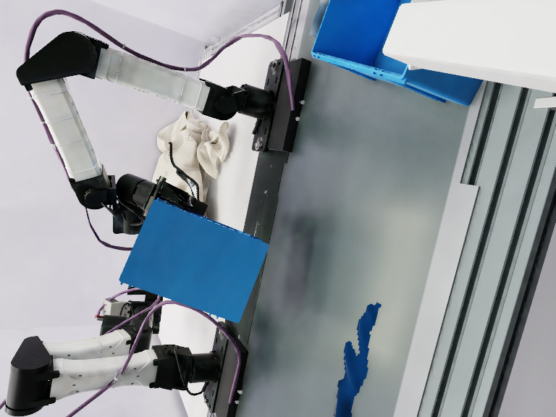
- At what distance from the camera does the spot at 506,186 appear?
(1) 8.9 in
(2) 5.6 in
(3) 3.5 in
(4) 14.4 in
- (4) 14.4 in
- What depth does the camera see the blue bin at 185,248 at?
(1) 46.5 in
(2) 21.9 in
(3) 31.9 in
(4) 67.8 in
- (2) 21.9 in
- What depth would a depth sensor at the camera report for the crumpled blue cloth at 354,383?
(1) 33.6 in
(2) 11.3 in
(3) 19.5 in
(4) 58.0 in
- (3) 19.5 in
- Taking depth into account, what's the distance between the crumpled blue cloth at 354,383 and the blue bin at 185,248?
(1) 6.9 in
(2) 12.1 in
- (2) 12.1 in
